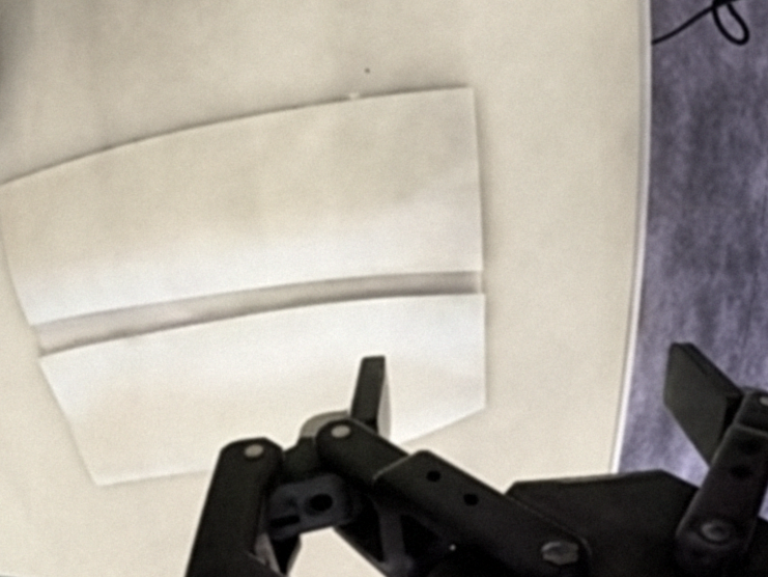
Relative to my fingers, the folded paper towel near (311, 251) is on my left.
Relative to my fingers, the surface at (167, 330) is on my left.
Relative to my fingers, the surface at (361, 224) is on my left.
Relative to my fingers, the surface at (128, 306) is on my left.
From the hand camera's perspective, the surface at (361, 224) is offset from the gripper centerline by three centimetres up.
